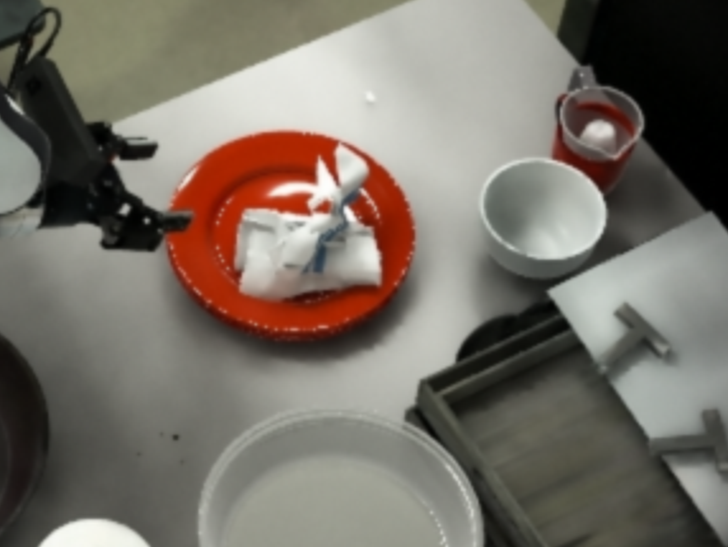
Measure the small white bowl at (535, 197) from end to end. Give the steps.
True size ≈ 13.4 cm
Edge pixels: (479, 217), (605, 217)
Apparent size = 605 - 479 = 126 px
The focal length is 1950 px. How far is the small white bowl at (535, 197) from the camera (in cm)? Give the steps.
Depth = focal length * true size / apparent size = 1950 * 13.4 / 126 = 207.4 cm
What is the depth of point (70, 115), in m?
1.746
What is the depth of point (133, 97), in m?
3.392
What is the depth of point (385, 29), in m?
2.255
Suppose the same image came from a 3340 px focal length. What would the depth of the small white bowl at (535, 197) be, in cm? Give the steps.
Depth = focal length * true size / apparent size = 3340 * 13.4 / 126 = 355.2 cm
